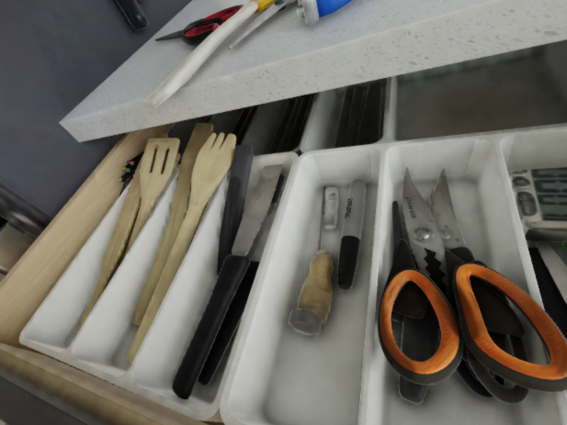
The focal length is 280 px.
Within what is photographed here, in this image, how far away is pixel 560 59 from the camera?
352mm

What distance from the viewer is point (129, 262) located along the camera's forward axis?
32.5 cm

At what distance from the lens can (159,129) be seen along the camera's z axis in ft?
1.74

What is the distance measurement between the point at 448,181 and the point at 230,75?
0.832 ft

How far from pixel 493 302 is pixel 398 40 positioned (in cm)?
20.2

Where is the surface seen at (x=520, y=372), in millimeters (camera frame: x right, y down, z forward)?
(114, 79, 146)

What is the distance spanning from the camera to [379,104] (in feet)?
1.38

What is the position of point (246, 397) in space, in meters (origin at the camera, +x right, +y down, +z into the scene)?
(-0.030, 0.143, 0.209)

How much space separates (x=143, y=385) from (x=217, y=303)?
90 mm

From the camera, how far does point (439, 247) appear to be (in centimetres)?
23.7

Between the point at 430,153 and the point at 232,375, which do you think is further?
the point at 430,153

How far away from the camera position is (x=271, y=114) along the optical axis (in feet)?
1.59

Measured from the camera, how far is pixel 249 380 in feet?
0.70

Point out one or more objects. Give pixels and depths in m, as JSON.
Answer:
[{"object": "utensils", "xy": [236, 251], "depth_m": 0.296}, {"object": "orange handled scissors", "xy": [460, 278], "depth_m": 0.196}, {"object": "wooden slotted spatula", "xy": [151, 195], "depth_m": 0.394}]

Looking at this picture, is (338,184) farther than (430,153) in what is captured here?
Yes

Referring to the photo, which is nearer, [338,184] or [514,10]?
[514,10]

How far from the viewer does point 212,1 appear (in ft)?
1.89

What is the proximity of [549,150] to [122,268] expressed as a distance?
1.463 ft
